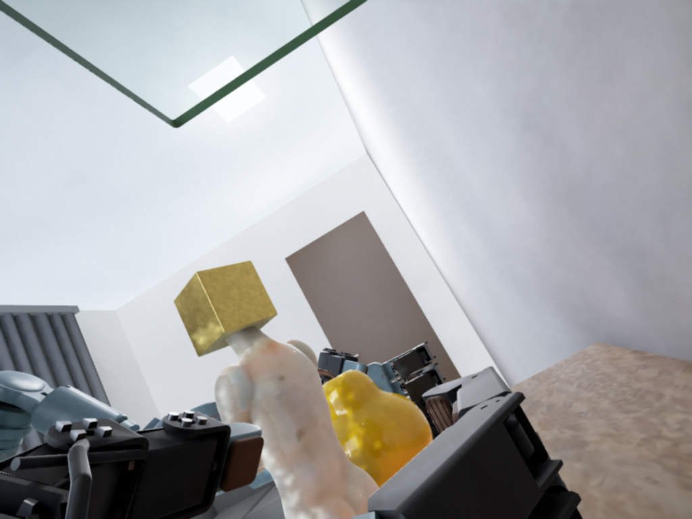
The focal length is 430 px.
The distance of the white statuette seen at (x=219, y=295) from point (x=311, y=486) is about 0.133 metres.
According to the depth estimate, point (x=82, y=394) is 0.747 metres from the camera.
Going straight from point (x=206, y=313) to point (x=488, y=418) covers 0.217 metres.
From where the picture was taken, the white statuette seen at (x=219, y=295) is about 0.282 metres away.
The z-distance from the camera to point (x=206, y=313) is 0.281 metres.
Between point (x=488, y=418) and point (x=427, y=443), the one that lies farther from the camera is point (x=427, y=443).
